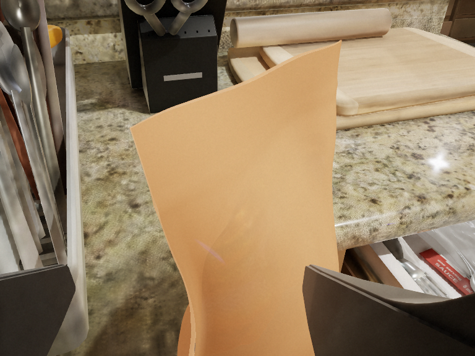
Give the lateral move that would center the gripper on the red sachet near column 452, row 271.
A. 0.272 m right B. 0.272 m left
A. 0.272 m right

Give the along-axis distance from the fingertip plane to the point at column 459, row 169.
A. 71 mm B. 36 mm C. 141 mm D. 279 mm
D. 279 mm

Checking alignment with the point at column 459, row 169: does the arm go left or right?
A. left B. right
B. right

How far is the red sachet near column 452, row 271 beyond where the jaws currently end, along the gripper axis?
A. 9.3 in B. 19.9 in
A. 9.3 in

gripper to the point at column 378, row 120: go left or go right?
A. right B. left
A. right

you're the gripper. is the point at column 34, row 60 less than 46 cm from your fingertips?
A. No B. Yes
B. Yes

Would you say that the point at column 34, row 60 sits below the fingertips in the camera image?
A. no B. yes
A. no

